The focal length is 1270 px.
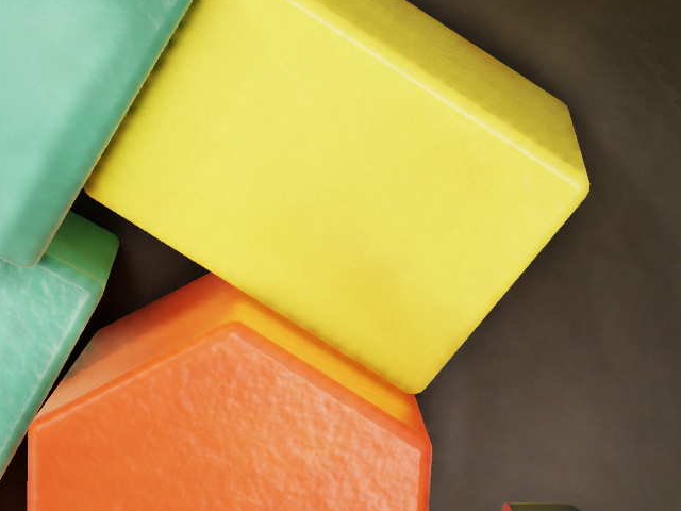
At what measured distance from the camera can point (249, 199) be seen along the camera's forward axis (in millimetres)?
120

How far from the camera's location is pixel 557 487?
155mm

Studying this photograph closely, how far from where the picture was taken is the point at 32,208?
115mm

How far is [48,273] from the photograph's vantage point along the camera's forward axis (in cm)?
12.3

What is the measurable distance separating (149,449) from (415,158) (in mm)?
36

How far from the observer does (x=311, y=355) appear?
0.118 m

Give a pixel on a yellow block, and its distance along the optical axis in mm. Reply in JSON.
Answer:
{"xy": [389, 152], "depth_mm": 117}

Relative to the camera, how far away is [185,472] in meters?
0.114

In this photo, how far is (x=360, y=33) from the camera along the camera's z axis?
11.4 cm

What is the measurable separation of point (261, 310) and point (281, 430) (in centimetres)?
1.4

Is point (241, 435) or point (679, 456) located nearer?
point (241, 435)

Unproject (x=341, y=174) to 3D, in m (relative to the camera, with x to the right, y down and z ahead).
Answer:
(0.000, -0.008, 0.118)

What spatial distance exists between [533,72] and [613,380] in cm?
3.8

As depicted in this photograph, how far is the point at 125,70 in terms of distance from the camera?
0.359 ft

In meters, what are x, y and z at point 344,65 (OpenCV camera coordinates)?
(0.000, -0.017, 0.115)

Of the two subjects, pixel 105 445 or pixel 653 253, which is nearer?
pixel 105 445

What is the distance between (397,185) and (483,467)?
0.170 ft
